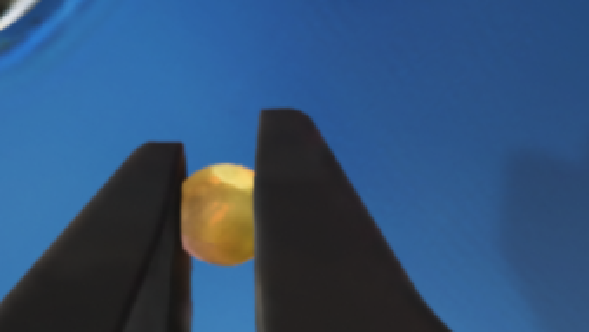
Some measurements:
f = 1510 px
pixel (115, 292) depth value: 77 mm
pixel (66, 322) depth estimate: 74 mm
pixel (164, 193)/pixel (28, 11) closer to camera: pixel (164, 193)
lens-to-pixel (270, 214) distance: 80 mm
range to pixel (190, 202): 100 mm
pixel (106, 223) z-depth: 87 mm
